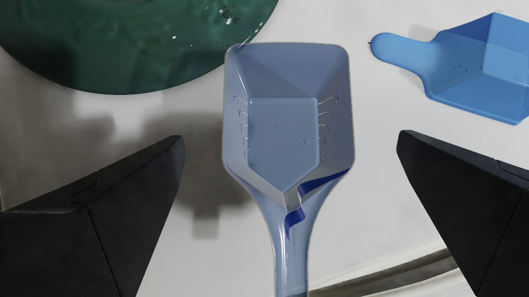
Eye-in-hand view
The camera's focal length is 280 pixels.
vertical error from the gripper axis to the blue measuring cup at column 528, row 66, wrist view (centimeters; count up as positive): 1.4
side shift to align with the blue measuring cup at column 528, row 66 (centimeters; count right as positive): 15.3
measured fingertip distance to the clear blue measuring cup at column 270, row 137 (centimeters): 9.0
TCP lateral offset to point column 393, row 219 (centimeters; count right as positive): 7.7
the blue measuring cup at column 528, row 66 observed depth (centimeters): 17.3
TCP to point column 393, row 219 along tool axis (centimeters): 4.8
point column 23, row 136 left/right of gripper: left
